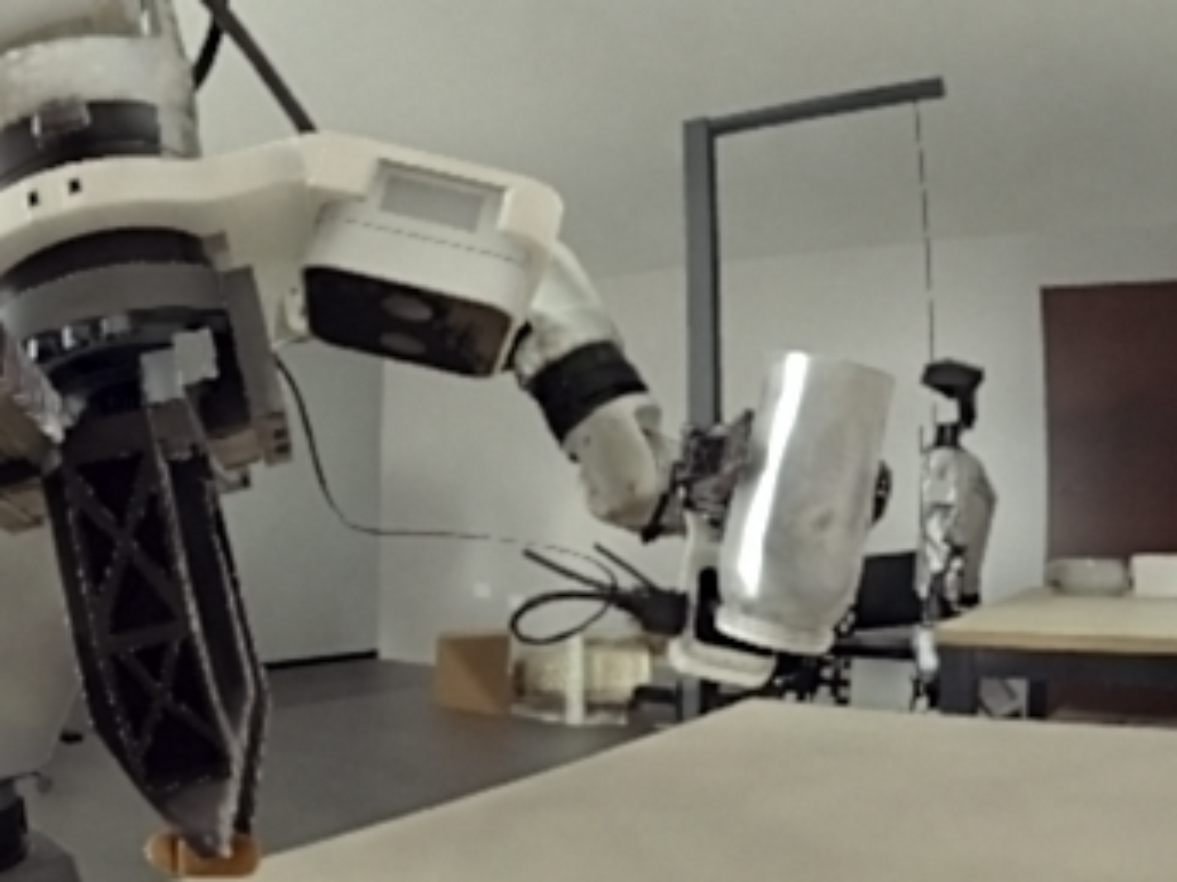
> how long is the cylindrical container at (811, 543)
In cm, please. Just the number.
10.7
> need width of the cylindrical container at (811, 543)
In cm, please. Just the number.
5.1
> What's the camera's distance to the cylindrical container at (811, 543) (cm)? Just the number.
35.8
